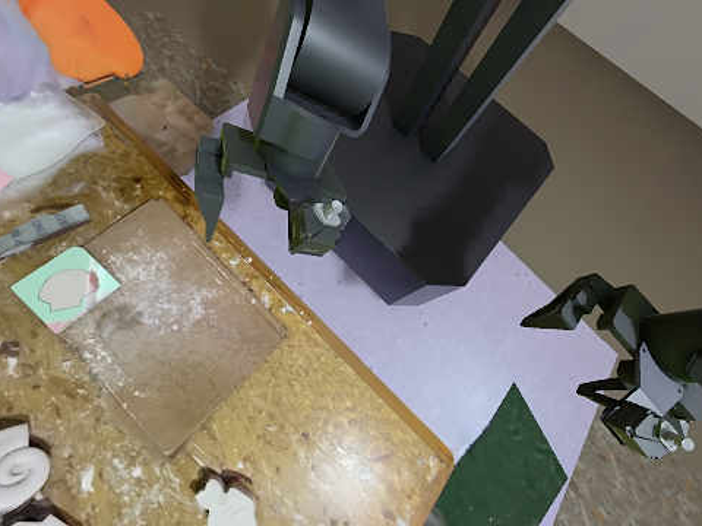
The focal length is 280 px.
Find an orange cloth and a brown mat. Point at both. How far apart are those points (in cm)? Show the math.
Orange cloth: at (75, 40), depth ≈ 67.6 cm
Brown mat: at (187, 364), depth ≈ 36.7 cm
Gap across the image ≈ 78.8 cm
Depth gap = 67.6 - 36.7 = 30.9 cm
Straight-line distance = √(gap across the image² + depth gap²) = √(78.8² + 30.9²) = 84.6 cm
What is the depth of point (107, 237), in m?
0.40
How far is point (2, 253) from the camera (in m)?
0.36
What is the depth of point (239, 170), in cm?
20.0
